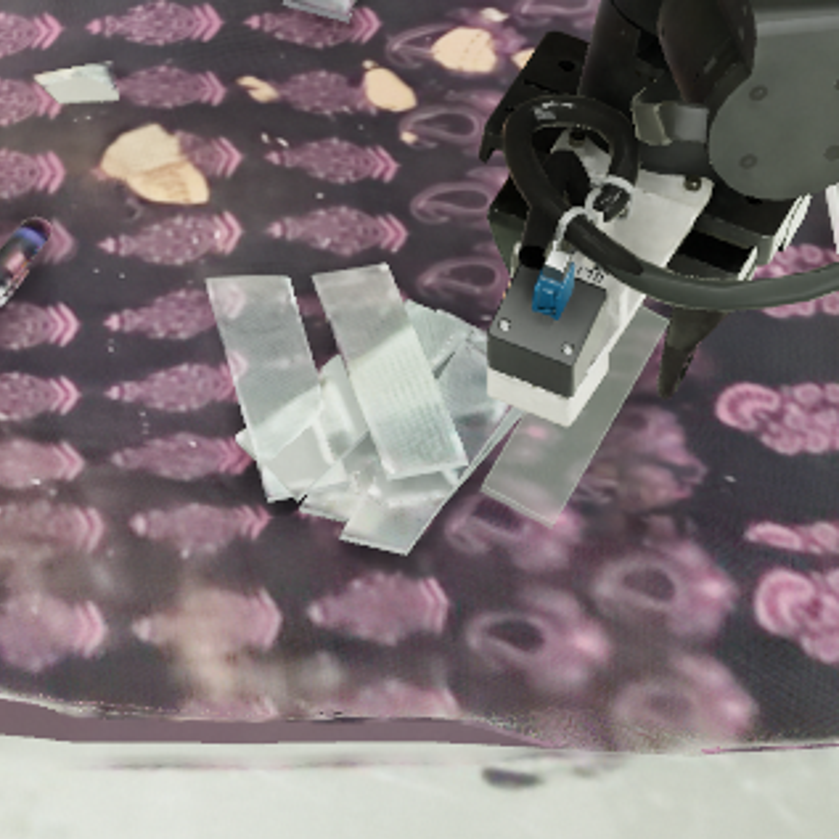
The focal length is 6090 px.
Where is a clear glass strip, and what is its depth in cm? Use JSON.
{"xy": [395, 422], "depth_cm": 200.2}
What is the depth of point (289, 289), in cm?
205.6
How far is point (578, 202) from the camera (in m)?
1.907
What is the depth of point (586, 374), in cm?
190.8
